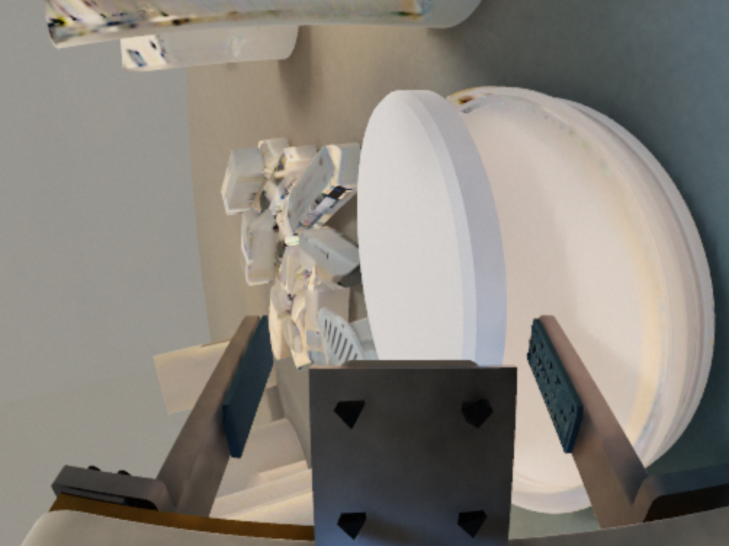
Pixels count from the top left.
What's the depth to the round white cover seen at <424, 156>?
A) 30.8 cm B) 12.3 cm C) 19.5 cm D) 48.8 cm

C

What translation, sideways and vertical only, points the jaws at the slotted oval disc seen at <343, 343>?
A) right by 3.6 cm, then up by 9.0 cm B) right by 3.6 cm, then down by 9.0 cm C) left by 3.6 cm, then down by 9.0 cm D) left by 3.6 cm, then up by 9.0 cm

C

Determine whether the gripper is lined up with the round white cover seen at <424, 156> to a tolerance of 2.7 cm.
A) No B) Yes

A

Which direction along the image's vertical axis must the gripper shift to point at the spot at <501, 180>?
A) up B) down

A

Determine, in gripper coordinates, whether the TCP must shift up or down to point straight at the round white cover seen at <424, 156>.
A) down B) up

B

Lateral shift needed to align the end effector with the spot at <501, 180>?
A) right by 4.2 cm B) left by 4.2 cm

A

